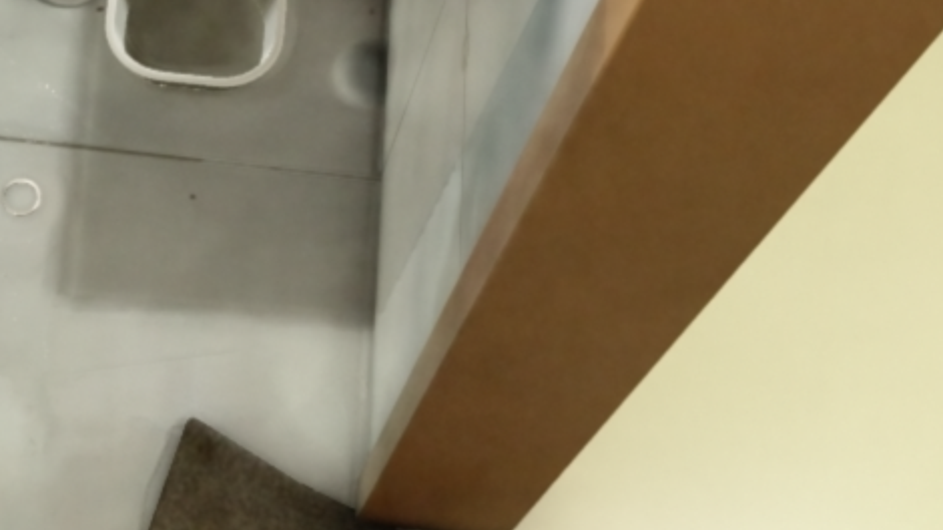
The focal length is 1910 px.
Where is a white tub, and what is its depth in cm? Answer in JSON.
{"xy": [229, 23], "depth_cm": 206.9}
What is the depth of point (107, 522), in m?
1.83
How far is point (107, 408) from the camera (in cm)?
187.7
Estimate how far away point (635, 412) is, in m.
1.93
